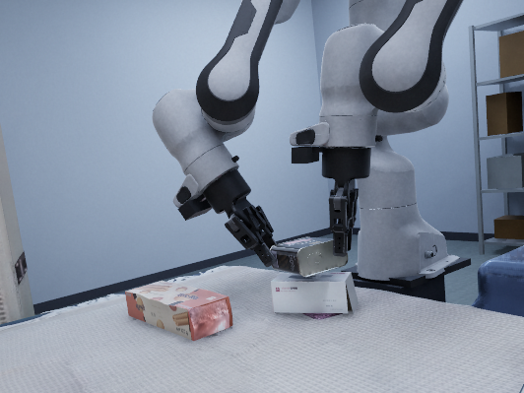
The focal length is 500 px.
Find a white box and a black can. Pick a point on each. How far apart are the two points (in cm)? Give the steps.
White box: at (330, 297), depth ≈ 82.5 cm
Black can: at (299, 256), depth ≈ 79.3 cm
Offset across the image ≈ 9.0 cm
Depth offset = 82.5 - 79.3 = 3.2 cm
Total distance = √(offset across the image² + depth offset²) = √(9.0² + 3.2²) = 9.6 cm
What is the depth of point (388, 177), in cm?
95.4
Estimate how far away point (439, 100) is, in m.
0.879
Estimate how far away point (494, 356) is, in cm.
61.1
